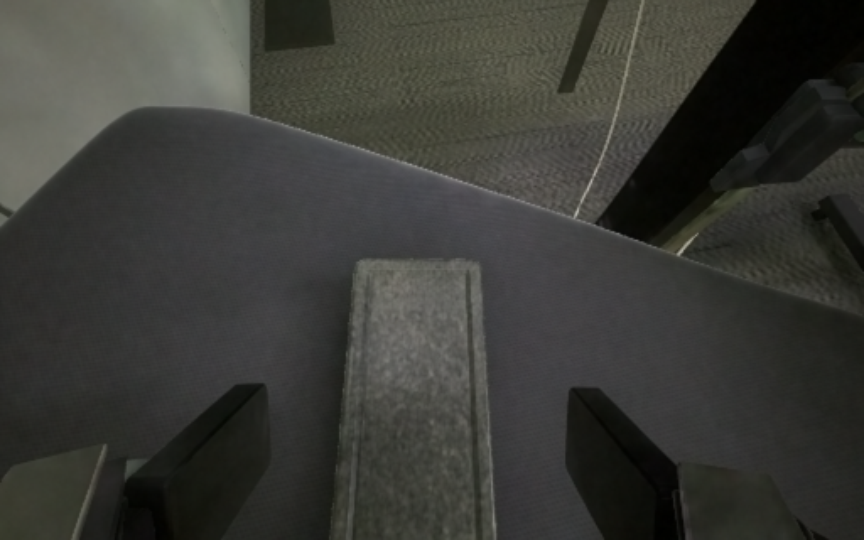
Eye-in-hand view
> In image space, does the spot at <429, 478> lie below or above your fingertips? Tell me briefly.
In the photo, the spot at <429, 478> is below the fingertips.
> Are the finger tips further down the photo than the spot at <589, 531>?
No.
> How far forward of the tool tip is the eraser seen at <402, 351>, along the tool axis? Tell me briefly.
Looks like 3.3cm.
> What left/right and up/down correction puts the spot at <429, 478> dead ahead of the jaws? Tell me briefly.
Go 0.2cm to the right and 2.9cm down.
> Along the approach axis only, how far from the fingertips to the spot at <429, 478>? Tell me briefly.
Approximately 1.3cm.
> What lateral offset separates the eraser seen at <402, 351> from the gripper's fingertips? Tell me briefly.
Estimate: 0.7cm to the left.
